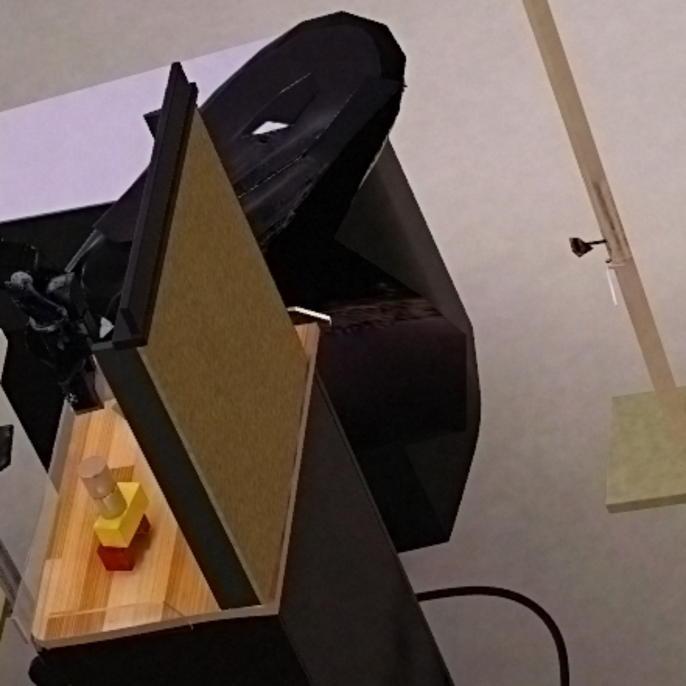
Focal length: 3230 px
Query: Need depth of the yellow block at [122, 537] from the camera. Give it in cm. Round it.
Result: 315 centimeters
Query: How far off is point [120, 509] from whoever took this picture? Give it in cm. Round it.
Result: 315 centimeters
Query: Which of the two, point [383, 92] or point [2, 273], is further from the camera?
Result: point [383, 92]
Query: Give the depth of point [64, 111] relative to the camera. Give it in cm. Round it.
Result: 387 centimeters
